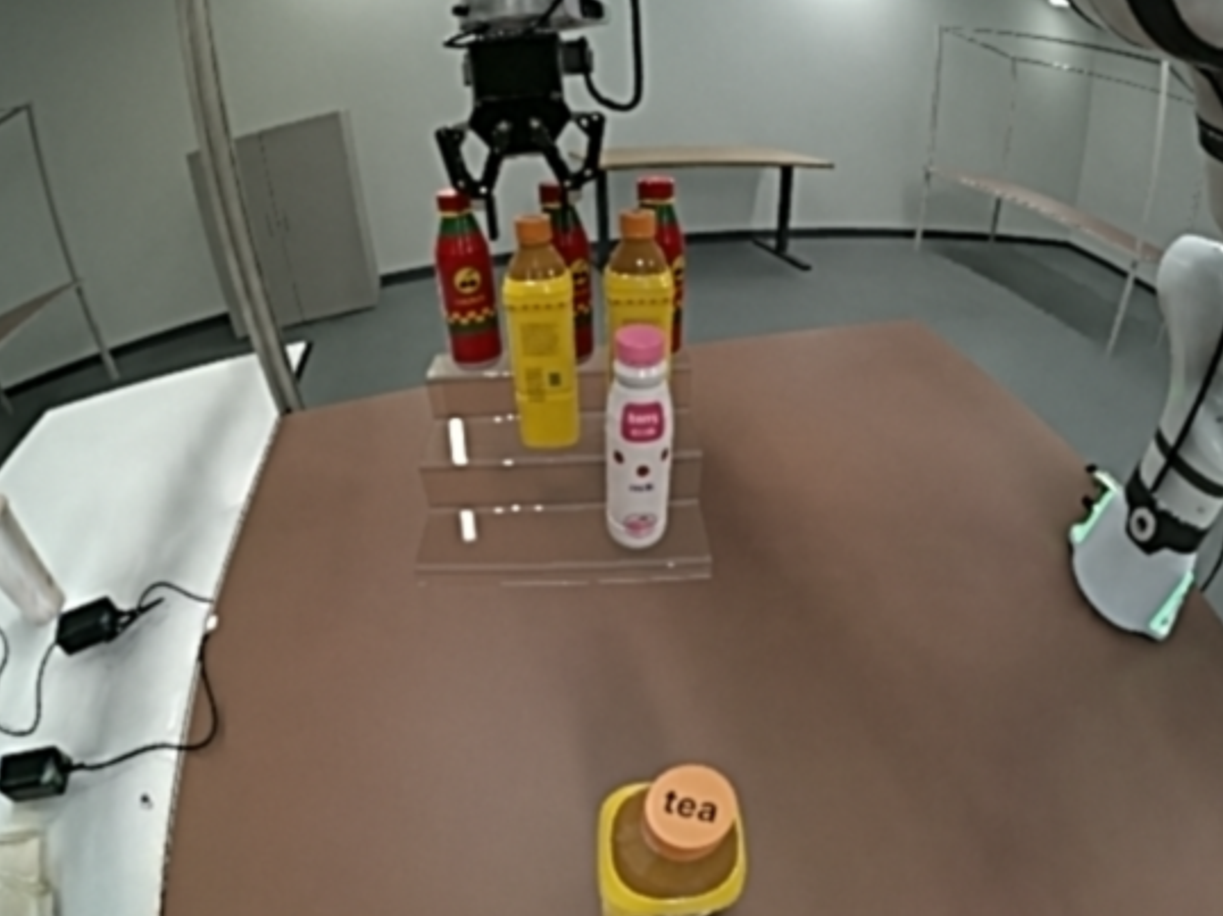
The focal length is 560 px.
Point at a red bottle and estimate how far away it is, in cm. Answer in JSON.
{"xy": [462, 257], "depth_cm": 51.5}
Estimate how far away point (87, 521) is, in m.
0.638
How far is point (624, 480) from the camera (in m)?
0.479
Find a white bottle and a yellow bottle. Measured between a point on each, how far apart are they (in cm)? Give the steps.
White bottle: at (639, 494), depth ≈ 48.3 cm
Yellow bottle: at (555, 396), depth ≈ 52.6 cm
Gap in the image plane ≈ 11.5 cm
Depth gap = 52.6 − 48.3 = 4.3 cm
Distance = √(gap in the image plane² + depth gap²) = √(11.5² + 4.3²) = 12.3 cm
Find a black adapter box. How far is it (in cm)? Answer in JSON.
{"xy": [87, 617], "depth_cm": 45.8}
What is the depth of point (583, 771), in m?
0.375
